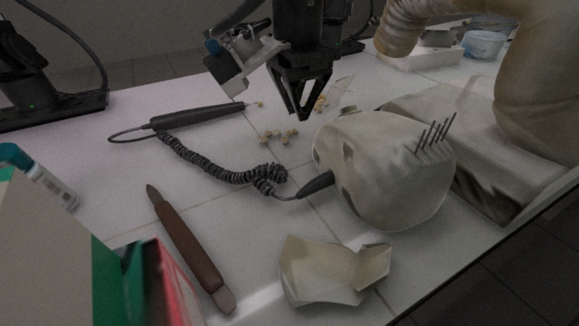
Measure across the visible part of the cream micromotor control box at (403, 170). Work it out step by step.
Physical span ≈ 14.4 cm
Opposite edges: (315, 164), (454, 174)
Apparent span = √((454 − 315)² + (174 − 164)²) = 139 px
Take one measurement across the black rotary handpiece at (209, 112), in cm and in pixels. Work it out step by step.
Physical span ≈ 19.1 cm
Opposite edges: (141, 127), (257, 103)
Apparent span = √((257 − 141)² + (127 − 103)²) = 118 px
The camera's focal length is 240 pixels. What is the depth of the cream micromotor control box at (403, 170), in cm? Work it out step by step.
Depth = focal length × physical span / apparent span = 240 × 14.4 / 139 = 24.9 cm
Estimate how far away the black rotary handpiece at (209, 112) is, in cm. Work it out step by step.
Depth = focal length × physical span / apparent span = 240 × 19.1 / 118 = 38.8 cm
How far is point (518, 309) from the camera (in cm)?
85.3
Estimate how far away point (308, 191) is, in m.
0.26
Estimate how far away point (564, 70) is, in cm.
18.8
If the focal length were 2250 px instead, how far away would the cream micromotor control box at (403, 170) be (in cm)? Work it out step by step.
Depth = focal length × physical span / apparent span = 2250 × 14.4 / 139 = 233.1 cm
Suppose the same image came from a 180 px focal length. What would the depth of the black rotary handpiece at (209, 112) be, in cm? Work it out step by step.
Depth = focal length × physical span / apparent span = 180 × 19.1 / 118 = 29.1 cm
